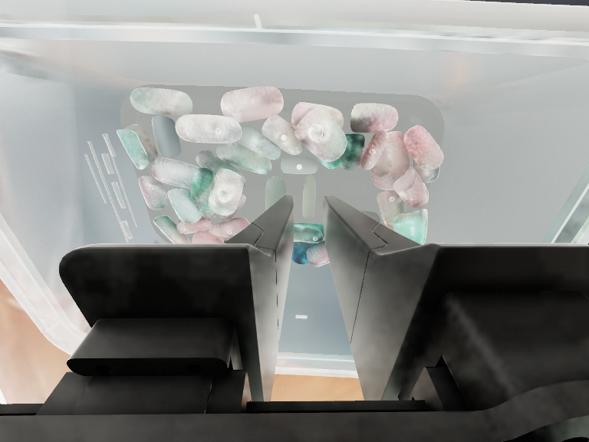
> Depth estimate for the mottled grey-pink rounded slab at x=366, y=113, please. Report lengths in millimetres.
98 millimetres
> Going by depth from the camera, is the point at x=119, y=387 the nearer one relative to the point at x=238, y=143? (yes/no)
yes
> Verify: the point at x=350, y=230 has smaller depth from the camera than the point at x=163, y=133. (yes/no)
yes
